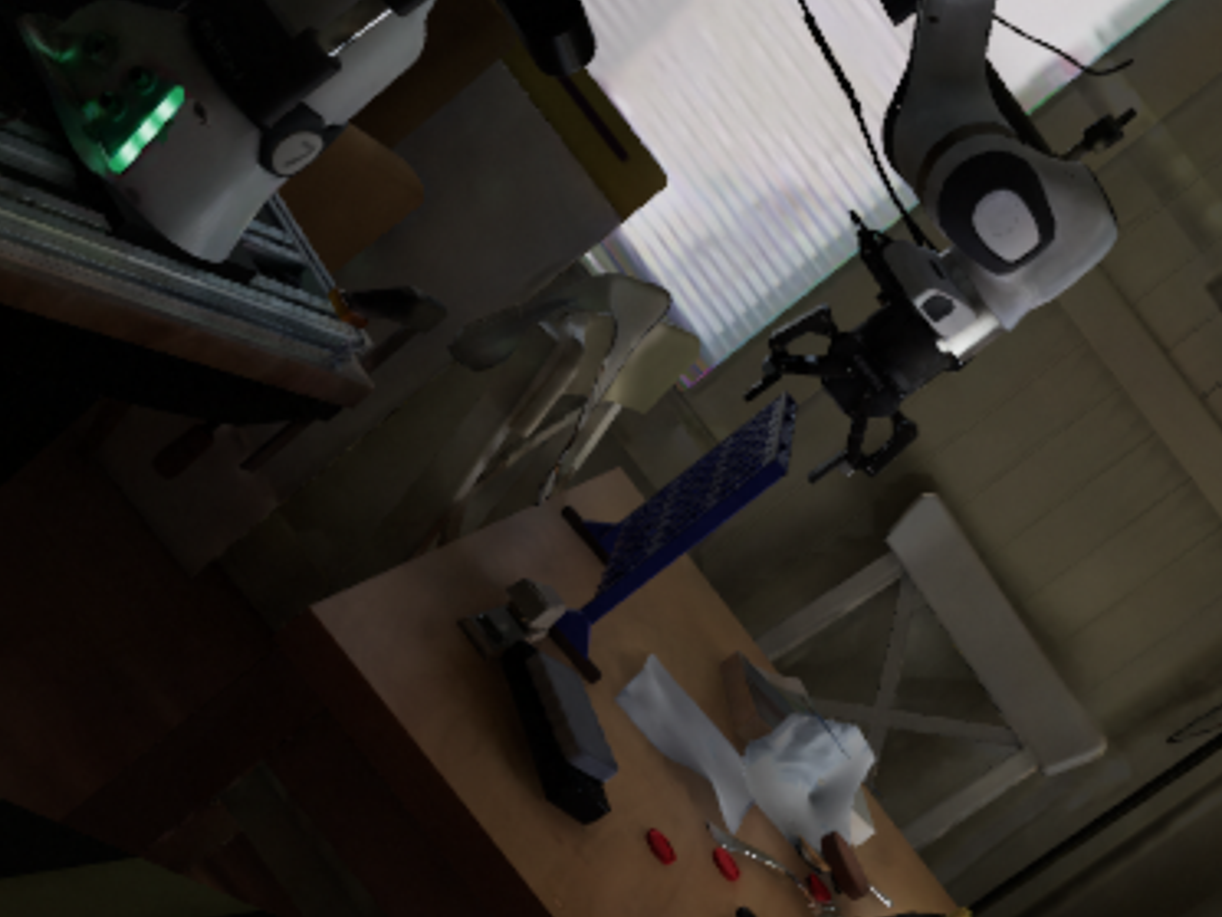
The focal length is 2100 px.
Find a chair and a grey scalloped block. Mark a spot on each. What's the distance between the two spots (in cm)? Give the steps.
Chair: pixel (967, 603), depth: about 288.4 cm
Grey scalloped block: pixel (546, 688), depth: about 157.6 cm
Difference across the image: about 43.8 cm
Depth difference = 288.4 - 157.6 = 130.8 cm
Total distance = sqrt(difference across the image^2 + depth difference^2) = sqrt(43.8^2 + 130.8^2) = 137.9 cm
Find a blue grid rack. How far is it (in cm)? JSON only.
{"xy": [747, 458], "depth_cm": 182.8}
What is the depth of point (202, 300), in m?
1.597
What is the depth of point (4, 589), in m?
2.571
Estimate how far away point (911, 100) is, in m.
1.744
